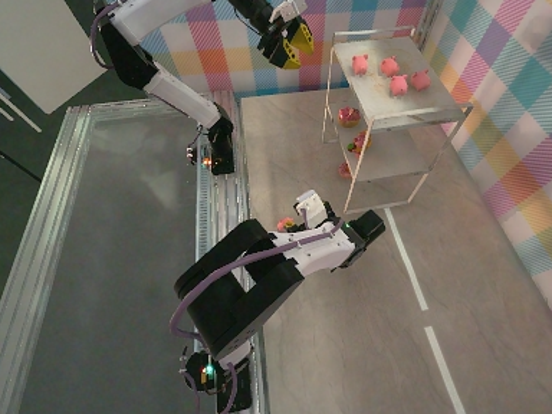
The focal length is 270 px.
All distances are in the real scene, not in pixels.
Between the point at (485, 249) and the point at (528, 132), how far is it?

In the real scene, the point at (528, 132) and the point at (485, 249) are separated by 318mm, point to point.

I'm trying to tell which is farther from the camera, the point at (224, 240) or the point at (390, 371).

Comparing the point at (390, 371) and the point at (224, 240), the more distant object is the point at (390, 371).

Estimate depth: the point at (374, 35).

Relative to the camera, the point at (374, 35) sits at a depth of 954mm.

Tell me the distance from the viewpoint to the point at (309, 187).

The range from the camera to the point at (309, 187) is 843mm.

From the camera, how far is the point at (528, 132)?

Looking through the camera, the point at (528, 132) is about 615mm away.

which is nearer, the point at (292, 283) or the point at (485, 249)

From the camera's viewpoint, the closer of the point at (292, 283) and the point at (485, 249) is the point at (292, 283).

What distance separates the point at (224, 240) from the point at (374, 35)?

A string stretched from the point at (224, 240) to the point at (374, 35) would measure 1015mm.

